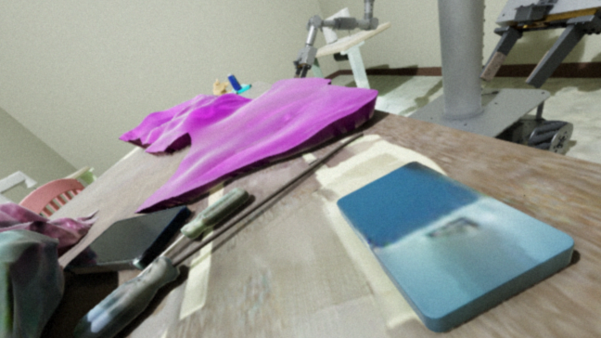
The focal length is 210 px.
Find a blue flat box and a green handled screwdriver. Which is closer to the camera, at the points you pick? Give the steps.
Blue flat box: pixel (437, 263), depth ≈ 10.4 cm
Green handled screwdriver: pixel (240, 196), depth ≈ 23.6 cm
Comparison: 10.4 < 23.6
Answer: blue flat box
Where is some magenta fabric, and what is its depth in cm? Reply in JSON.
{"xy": [269, 136], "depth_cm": 36.9}
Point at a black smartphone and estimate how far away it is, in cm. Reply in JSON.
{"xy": [130, 237], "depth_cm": 26.5}
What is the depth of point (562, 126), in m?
0.91
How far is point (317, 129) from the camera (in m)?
0.28
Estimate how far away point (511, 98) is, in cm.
103.0
